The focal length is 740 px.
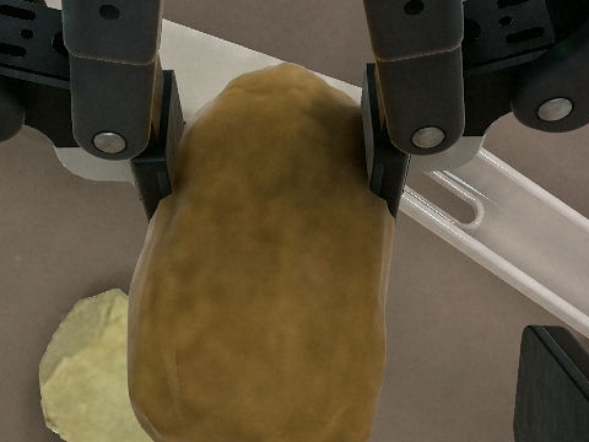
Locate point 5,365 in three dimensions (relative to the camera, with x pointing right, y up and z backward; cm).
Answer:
(-11.7, -5.9, -29.8)

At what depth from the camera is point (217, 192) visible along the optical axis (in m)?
0.122

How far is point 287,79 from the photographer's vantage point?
14.2 cm

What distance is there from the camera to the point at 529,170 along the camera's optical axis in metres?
0.331

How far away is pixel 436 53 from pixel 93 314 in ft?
0.721

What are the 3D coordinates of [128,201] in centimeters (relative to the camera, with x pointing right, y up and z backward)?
(-7.4, 0.8, -32.5)

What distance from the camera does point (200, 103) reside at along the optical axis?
0.282 meters

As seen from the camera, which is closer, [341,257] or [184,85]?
[341,257]

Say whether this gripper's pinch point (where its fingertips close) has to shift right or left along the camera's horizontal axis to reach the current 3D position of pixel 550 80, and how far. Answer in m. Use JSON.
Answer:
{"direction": "right", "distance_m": 0.044}

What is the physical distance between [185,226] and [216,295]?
0.56 inches

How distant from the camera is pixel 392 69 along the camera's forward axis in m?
0.103

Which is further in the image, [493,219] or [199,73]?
[199,73]

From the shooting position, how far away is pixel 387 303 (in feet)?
1.010

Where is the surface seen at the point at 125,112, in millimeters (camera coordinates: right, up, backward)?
(-25, 16, -110)

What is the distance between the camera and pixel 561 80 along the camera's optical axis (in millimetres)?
106

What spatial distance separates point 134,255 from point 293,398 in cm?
22.2

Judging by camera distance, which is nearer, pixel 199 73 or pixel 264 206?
pixel 264 206

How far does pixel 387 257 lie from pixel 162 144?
0.044 meters

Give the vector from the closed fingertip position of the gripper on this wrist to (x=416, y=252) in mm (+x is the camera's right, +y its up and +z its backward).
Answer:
(59, 9, -187)

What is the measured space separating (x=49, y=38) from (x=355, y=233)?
0.188 feet

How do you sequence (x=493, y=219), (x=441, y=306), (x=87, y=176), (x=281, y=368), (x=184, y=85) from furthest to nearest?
(x=441, y=306) > (x=184, y=85) > (x=493, y=219) > (x=87, y=176) > (x=281, y=368)

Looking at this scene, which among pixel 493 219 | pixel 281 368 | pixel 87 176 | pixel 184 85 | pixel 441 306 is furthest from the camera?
pixel 441 306

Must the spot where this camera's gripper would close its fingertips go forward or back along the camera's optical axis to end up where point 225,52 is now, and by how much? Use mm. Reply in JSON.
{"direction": "forward", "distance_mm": 161}

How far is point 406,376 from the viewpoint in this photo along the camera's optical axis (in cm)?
29.7

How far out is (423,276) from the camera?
1.025ft

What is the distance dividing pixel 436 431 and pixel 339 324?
0.197m

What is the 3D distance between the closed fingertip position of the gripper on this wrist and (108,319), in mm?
170
